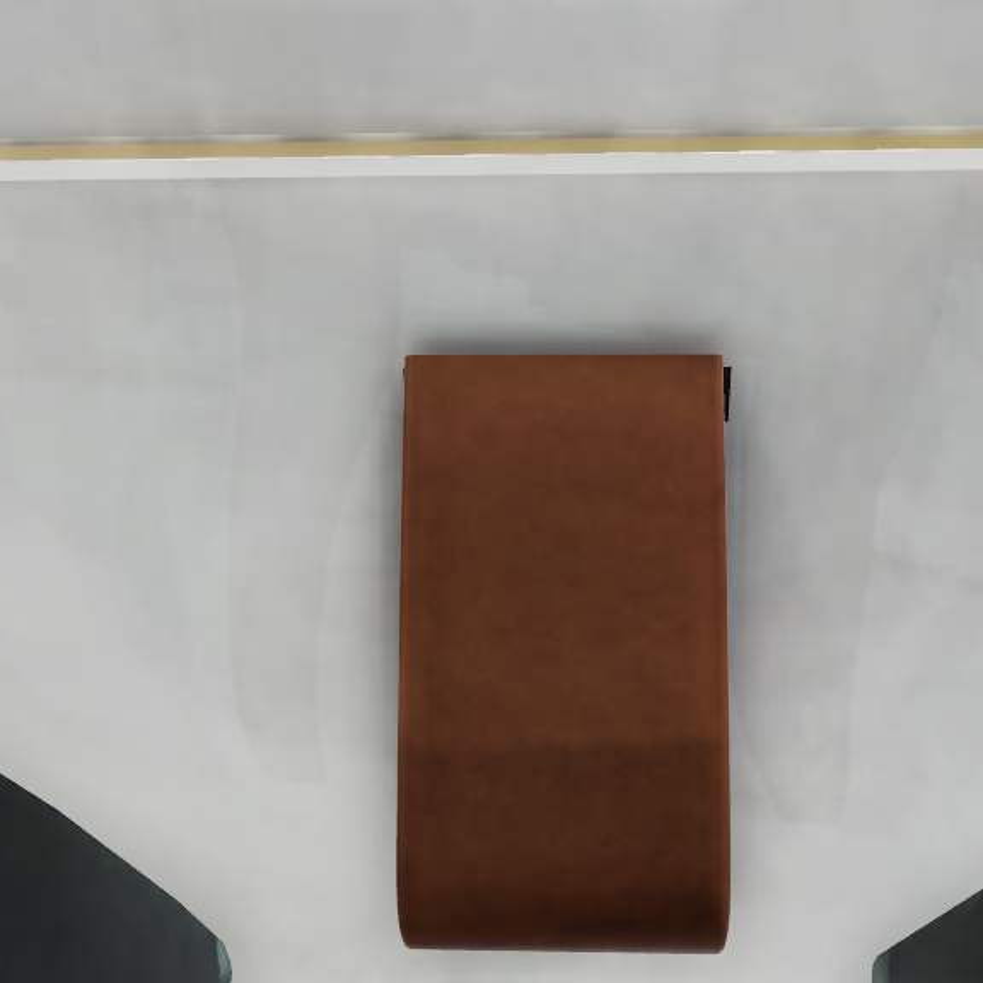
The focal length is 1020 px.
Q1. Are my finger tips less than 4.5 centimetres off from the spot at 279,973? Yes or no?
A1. Yes

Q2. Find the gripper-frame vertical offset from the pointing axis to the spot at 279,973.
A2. 1.5 centimetres down

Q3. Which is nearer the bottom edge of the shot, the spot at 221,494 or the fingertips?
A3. The fingertips

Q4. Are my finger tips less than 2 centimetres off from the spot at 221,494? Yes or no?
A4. No

